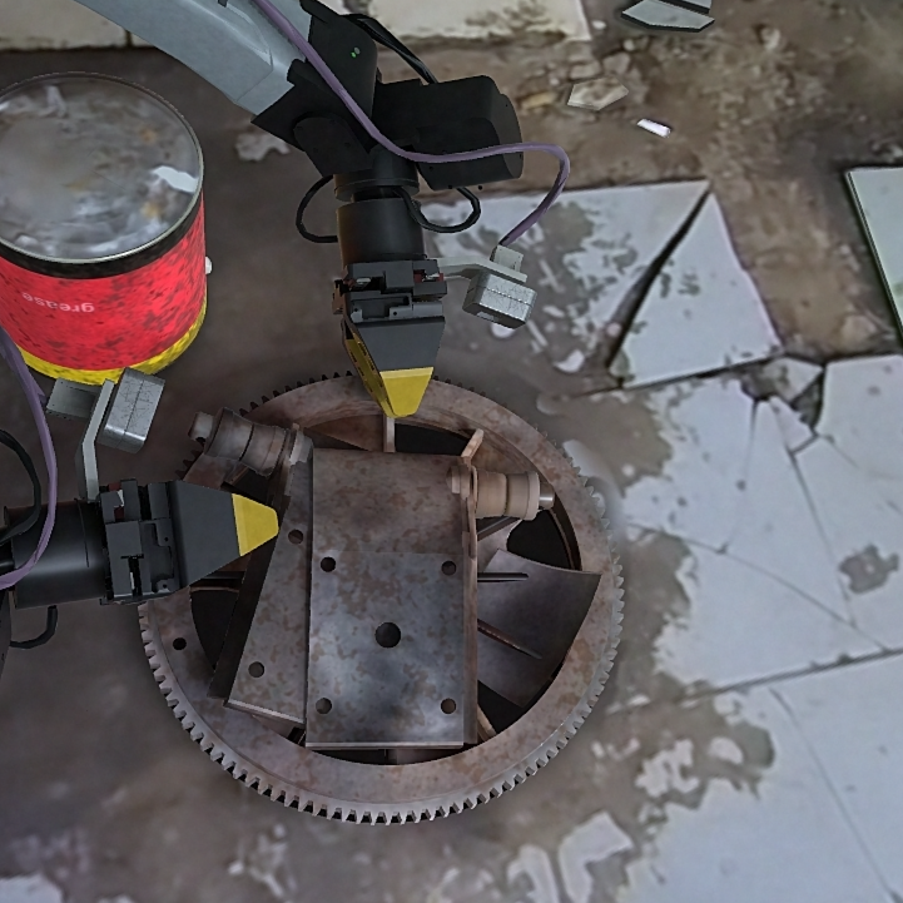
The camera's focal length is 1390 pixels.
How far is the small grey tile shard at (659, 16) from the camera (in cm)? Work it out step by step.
Real size ≈ 6.9 cm
Edge pixels: (631, 7), (701, 30)
Size in the image = √((701 − 631)² + (30 − 7)²) = 74 px
Depth = focal length × real size ÷ size in the image = 1390 × 6.9 ÷ 74 = 129.6 cm
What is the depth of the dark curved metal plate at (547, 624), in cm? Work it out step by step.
Real size ≈ 9.4 cm
Edge pixels: (492, 688), (547, 564)
Size in the image = √((547 − 492)² + (688 − 564)²) = 136 px
Depth = focal length × real size ÷ size in the image = 1390 × 9.4 ÷ 136 = 96.1 cm
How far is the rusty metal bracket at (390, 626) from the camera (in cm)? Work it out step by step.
Real size ≈ 19.9 cm
Edge pixels: (390, 452), (390, 748)
Size in the image = 748 − 452 = 296 px
Depth = focal length × real size ÷ size in the image = 1390 × 19.9 ÷ 296 = 93.4 cm
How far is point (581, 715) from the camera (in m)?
0.94
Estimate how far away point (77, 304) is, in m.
0.90
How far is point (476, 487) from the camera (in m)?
0.95
